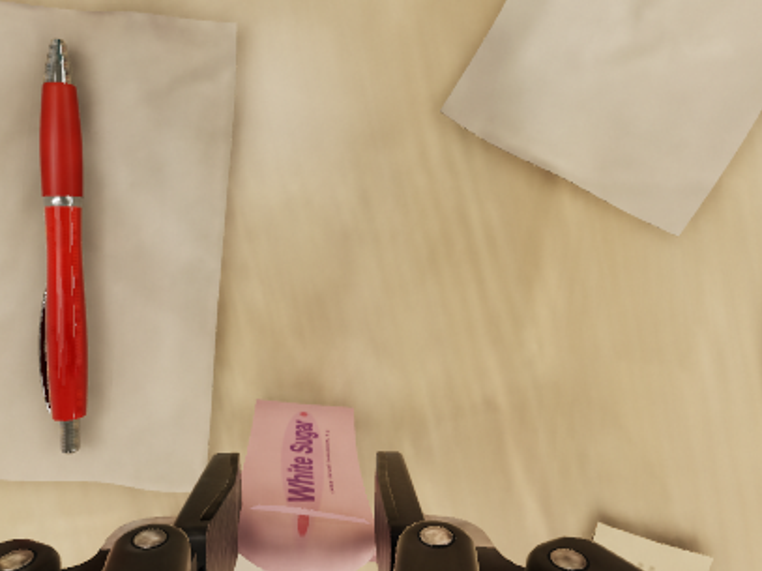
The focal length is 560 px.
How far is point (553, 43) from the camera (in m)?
0.20
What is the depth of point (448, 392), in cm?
20.3
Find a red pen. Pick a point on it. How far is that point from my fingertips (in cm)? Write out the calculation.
Where the fingertips would meet: pixel (306, 489), depth ≈ 13.4 cm
Red pen: pixel (57, 176), depth ≈ 18.2 cm
Forward = object depth - fingertip depth = 18.2 - 13.4 = 4.8 cm
Right of the fingertips ≈ -8.3 cm
Down from the fingertips ≈ -8.1 cm
Total distance = sqrt(forward^2 + right^2 + down^2) = sqrt(4.8^2 + (-8.3)^2 + (-8.1)^2) = 12.6 cm
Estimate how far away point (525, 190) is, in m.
0.20
